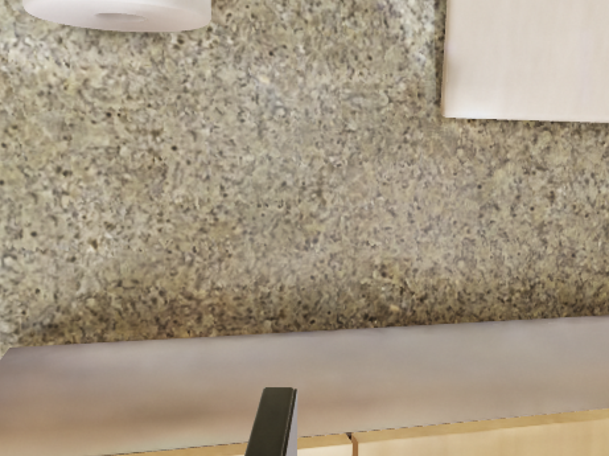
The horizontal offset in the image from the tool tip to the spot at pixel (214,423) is 5.2 inches to the left.
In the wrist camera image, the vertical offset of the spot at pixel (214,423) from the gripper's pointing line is 6.7 inches down.
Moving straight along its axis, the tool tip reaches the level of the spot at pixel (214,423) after 12.8 inches.
